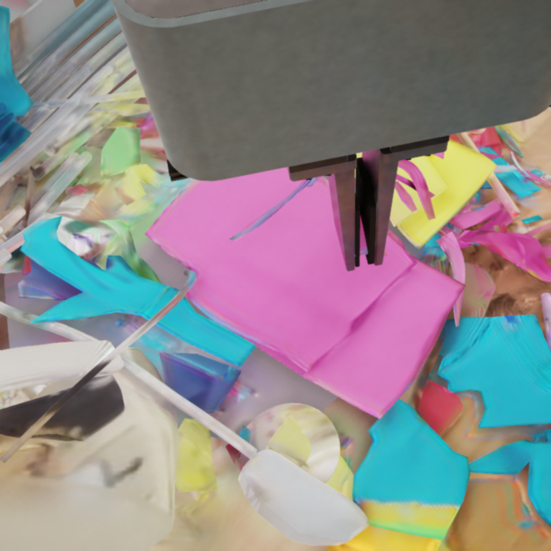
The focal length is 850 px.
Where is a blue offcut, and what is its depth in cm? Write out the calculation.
Location: (412, 498)
Opposite edges: (394, 531), (428, 425)
Apparent span = √((428 - 394)² + (531 - 425)²) = 111 px
True span ≈ 5.8 cm
Distance = focal length · true span / apparent span = 850 · 5.8 / 111 = 44.4 cm
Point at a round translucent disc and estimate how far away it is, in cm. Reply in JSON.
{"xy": [319, 459], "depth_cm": 44.4}
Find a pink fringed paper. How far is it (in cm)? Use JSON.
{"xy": [418, 184], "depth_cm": 43.6}
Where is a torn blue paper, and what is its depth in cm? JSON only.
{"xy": [133, 295], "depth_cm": 47.3}
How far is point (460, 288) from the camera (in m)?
0.474
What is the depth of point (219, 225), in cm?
49.2
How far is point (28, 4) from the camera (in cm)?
64.5
